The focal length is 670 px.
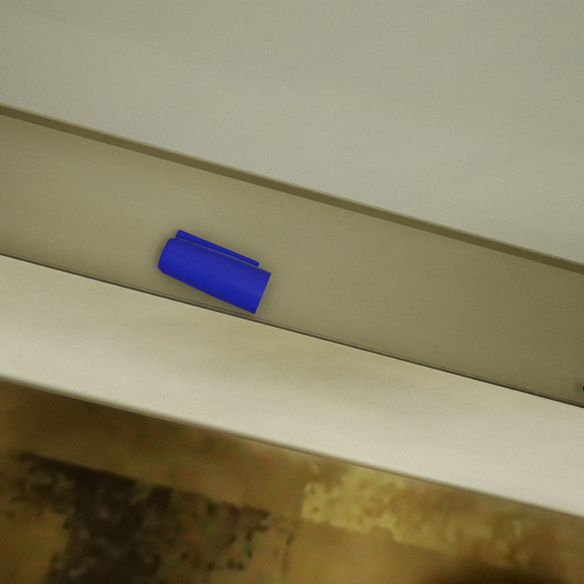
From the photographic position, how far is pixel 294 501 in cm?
100.5

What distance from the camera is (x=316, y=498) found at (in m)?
1.012

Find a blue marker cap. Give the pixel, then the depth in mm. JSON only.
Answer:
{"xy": [182, 258], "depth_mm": 221}

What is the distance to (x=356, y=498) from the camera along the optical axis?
1022 millimetres

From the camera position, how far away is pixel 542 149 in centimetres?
19.8

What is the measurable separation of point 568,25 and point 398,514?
3.163 feet

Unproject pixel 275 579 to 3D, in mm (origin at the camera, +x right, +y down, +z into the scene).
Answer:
(-24, 414, 965)

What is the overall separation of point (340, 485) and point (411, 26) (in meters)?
0.933

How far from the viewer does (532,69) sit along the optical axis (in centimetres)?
16.9

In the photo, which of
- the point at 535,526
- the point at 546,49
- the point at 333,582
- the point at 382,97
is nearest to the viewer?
the point at 546,49

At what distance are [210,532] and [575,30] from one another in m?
0.930

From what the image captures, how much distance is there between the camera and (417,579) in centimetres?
99.9

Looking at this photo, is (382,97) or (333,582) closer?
(382,97)

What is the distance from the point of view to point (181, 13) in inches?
6.95

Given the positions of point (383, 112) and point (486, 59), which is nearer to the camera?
point (486, 59)

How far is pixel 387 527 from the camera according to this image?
101.5 centimetres

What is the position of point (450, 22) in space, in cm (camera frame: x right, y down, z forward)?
(3.8, -6.4, 16.0)

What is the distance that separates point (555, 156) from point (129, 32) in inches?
5.04
